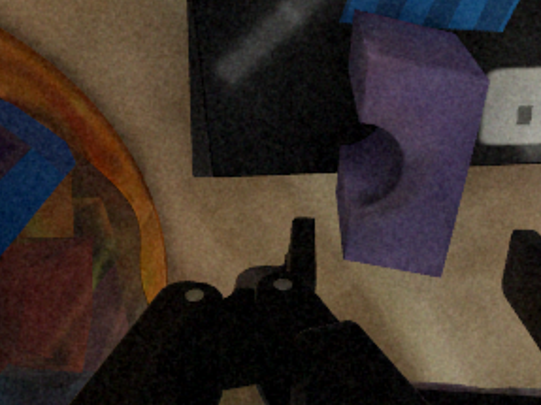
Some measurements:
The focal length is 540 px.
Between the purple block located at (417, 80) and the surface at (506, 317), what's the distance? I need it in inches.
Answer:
That's roughly 8.6 inches.
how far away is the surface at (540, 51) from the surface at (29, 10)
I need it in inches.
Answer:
It comes to 7.9 inches.
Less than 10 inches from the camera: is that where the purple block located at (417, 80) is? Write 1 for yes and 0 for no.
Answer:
1
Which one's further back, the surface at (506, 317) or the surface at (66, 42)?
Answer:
The surface at (506, 317).
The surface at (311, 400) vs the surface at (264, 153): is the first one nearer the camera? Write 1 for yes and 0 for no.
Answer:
1
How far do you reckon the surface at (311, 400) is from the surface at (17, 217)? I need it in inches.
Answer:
Around 5.7 inches.
